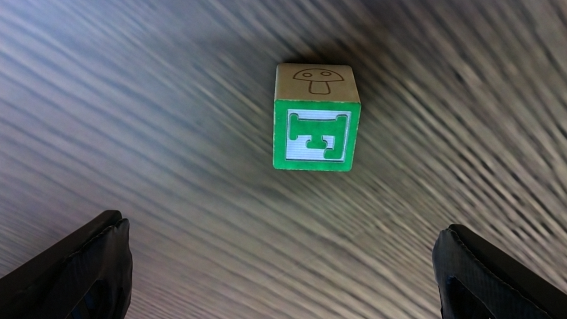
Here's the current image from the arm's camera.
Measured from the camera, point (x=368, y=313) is 10 inches away.
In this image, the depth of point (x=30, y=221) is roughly 9 inches.
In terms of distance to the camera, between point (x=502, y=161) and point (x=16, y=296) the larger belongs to point (x=502, y=161).
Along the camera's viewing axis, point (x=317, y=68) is 6 inches out.
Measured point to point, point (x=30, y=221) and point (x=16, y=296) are 7 inches apart.
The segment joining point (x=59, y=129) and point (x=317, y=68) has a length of 5 inches.
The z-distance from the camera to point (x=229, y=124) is 7 inches.
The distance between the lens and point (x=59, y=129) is 7 inches.
